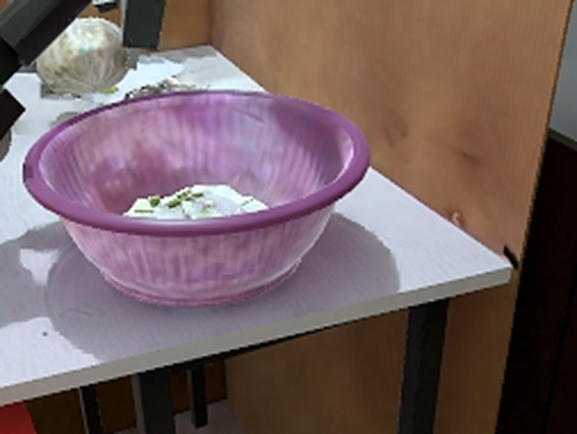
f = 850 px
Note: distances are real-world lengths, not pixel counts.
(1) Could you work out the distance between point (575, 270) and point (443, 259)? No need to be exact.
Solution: about 13 centimetres
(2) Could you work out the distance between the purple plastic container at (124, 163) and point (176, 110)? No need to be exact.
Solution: about 8 centimetres
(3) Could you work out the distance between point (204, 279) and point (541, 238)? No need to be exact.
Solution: about 32 centimetres
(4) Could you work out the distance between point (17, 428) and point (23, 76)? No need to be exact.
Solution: about 80 centimetres
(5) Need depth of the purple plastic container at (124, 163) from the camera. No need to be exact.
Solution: about 91 centimetres
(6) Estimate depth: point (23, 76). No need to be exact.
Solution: about 137 centimetres
